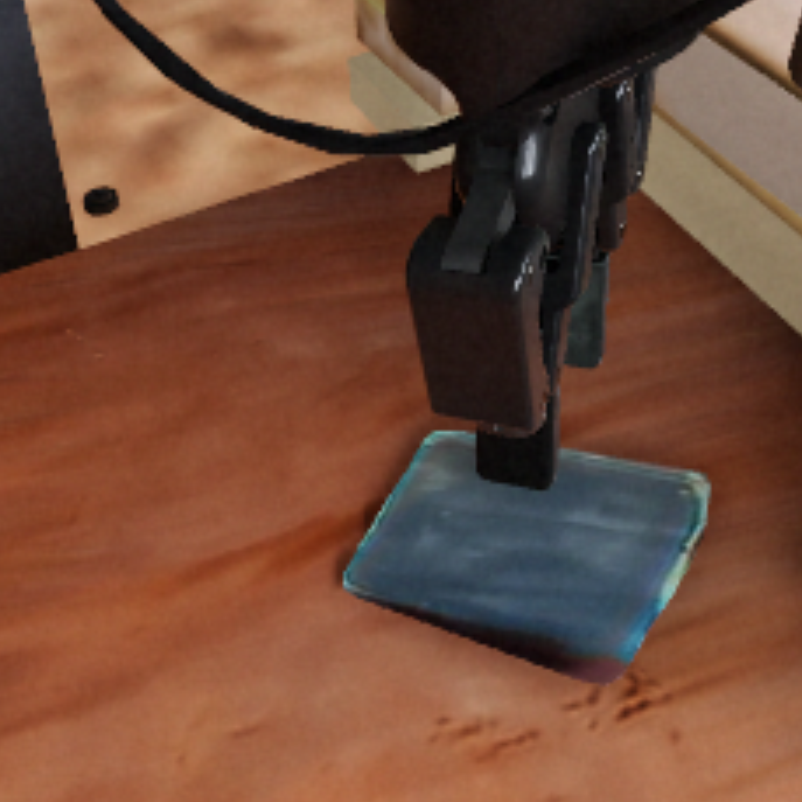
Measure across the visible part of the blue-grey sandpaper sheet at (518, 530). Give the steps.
Real size ≈ 8.8 cm
Edge pixels: (396, 485), (675, 589)
Size in pixels = √((675 - 396)² + (589 - 485)²) = 298 px
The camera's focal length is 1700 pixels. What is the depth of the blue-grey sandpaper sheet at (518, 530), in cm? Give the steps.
Distance from the camera = focal length · real size / size in pixels = 1700 · 8.8 / 298 = 50.2 cm
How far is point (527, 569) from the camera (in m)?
0.47
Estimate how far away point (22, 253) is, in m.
0.89
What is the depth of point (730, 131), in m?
0.53
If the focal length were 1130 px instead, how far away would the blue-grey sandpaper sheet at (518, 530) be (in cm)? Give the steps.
Distance from the camera = focal length · real size / size in pixels = 1130 · 8.8 / 298 = 33.4 cm
